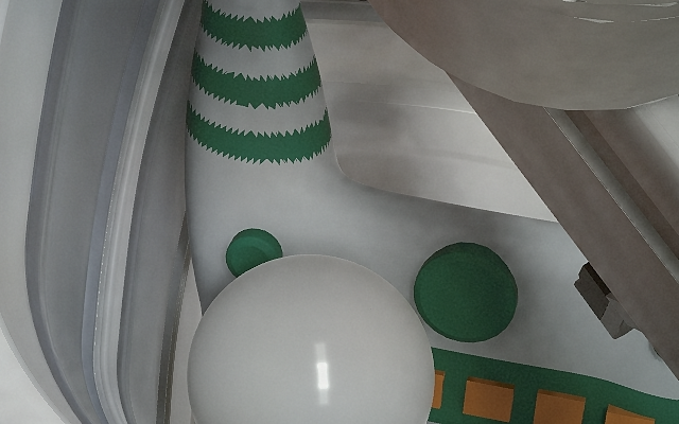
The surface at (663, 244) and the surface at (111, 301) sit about 7.3 inches from each other.
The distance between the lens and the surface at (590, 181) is 19.7 inches.
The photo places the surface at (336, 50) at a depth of 29.4 inches.
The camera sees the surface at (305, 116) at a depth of 26.8 inches.
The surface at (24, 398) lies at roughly 20.7 inches from the camera.
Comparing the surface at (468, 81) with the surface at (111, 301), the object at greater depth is the surface at (111, 301).
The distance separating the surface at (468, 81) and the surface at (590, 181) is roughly 2.0 inches.
